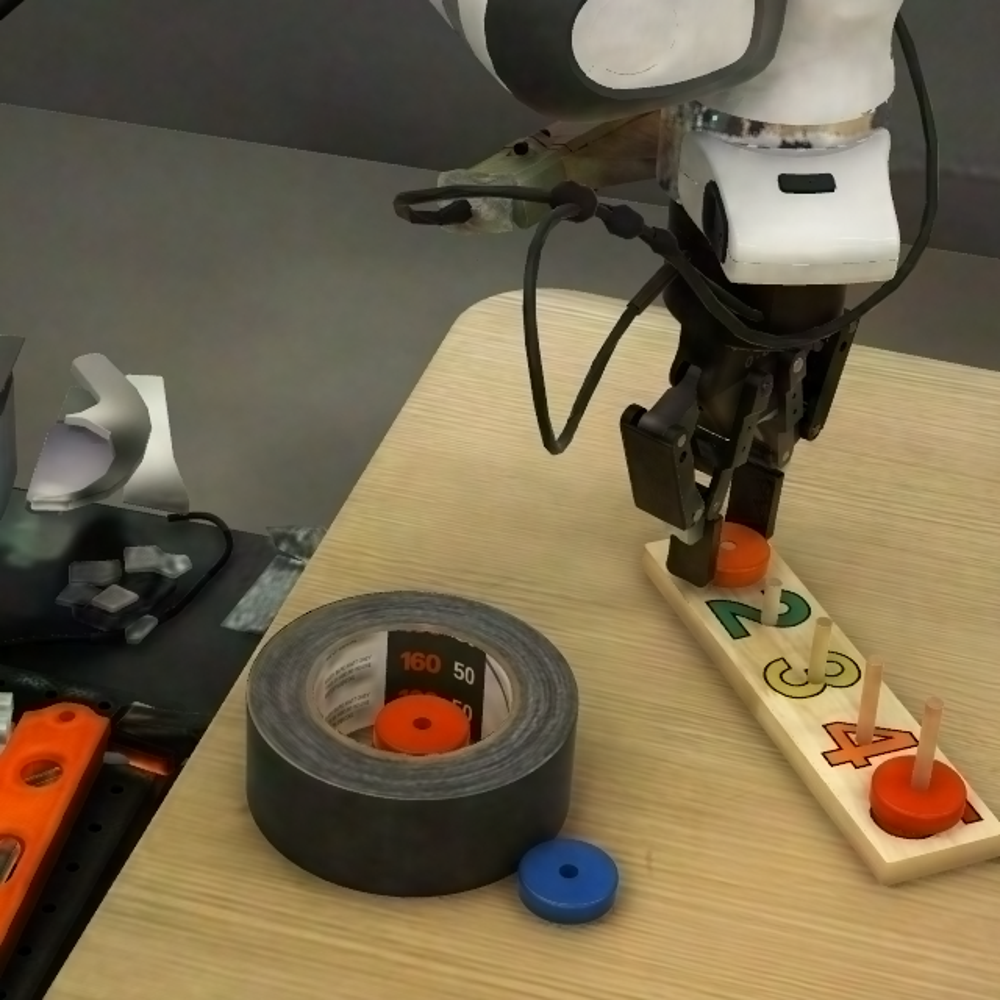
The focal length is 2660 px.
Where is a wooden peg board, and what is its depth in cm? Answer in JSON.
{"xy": [813, 724], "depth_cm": 106.8}
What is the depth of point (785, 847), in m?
1.025
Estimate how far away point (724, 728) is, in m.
1.082
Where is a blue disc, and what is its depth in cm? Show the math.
Pixel: (558, 878)
Edge pixels: (517, 882), (618, 882)
Size in the image = 618 − 517 = 101 px
True size ≈ 3.7 cm
Depth = focal length × true size / size in the image = 2660 × 3.7 / 101 = 97.4 cm
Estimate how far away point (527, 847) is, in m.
1.001
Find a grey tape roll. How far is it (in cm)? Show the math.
Pixel: (500, 682)
Edge pixels: (246, 743), (574, 743)
Size in the image = 574 − 246 = 328 px
True size ≈ 12.3 cm
Depth = focal length × true size / size in the image = 2660 × 12.3 / 328 = 99.8 cm
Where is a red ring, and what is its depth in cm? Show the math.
Pixel: (902, 805)
Edge pixels: (870, 785), (965, 805)
Size in the image = √((965 − 870)² + (805 − 785)²) = 97 px
True size ≈ 3.7 cm
Depth = focal length × true size / size in the image = 2660 × 3.7 / 97 = 101.5 cm
